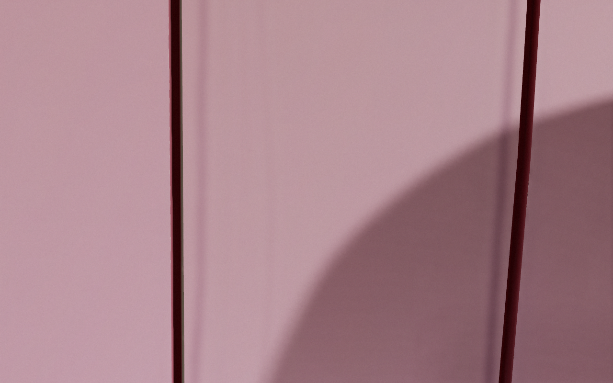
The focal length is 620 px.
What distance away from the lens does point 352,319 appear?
131 millimetres

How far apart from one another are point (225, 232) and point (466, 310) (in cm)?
5.3

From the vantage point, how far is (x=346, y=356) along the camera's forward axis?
0.132 metres

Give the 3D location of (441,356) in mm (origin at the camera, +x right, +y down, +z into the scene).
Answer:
(29, 35, 132)

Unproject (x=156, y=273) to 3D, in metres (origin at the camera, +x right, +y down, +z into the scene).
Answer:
(-0.031, 0.017, 0.130)

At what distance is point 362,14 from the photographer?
12.7 centimetres

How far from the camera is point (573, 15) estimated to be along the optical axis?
12.7 centimetres

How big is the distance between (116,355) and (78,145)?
0.044 m

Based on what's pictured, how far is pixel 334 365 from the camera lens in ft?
0.432

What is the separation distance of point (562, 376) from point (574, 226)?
0.105ft

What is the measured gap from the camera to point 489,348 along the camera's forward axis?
13.2cm

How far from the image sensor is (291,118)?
128 mm

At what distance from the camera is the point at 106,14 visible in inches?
4.98

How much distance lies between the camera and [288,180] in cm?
12.9

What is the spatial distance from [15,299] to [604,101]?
0.422 ft

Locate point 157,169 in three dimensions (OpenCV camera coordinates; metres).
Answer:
(-0.031, -0.005, 0.129)

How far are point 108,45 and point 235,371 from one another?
0.238 feet
